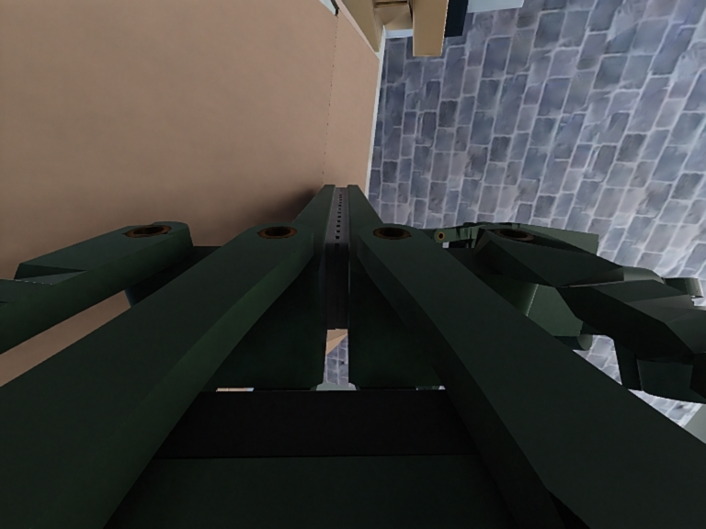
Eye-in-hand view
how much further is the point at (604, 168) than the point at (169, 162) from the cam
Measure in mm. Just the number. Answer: 763
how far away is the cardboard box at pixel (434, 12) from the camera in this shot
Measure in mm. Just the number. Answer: 316
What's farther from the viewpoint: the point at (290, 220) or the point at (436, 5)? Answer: point at (436, 5)
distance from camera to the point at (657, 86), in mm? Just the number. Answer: 739
